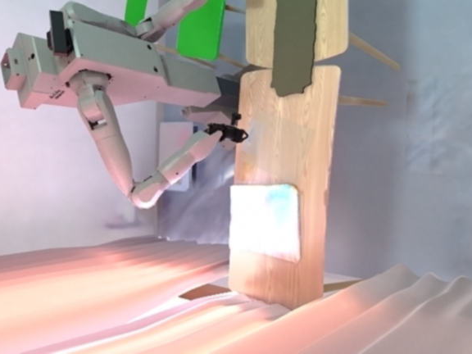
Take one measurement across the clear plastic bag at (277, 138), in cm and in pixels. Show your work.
Actual span: about 28.5 cm
Edges: (266, 171), (285, 119)
Span in the image = sqrt((285 - 266)^2 + (171 - 119)^2) = 55 px
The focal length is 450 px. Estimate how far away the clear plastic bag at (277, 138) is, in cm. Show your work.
Distance from the camera = focal length * actual span / span in the image = 450 * 28.5 / 55 = 233.2 cm
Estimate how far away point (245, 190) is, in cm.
235.7
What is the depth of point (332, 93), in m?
2.085
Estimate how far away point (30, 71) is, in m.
1.790
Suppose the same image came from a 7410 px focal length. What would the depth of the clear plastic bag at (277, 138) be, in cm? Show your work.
Distance from the camera = focal length * actual span / span in the image = 7410 * 28.5 / 55 = 3839.7 cm
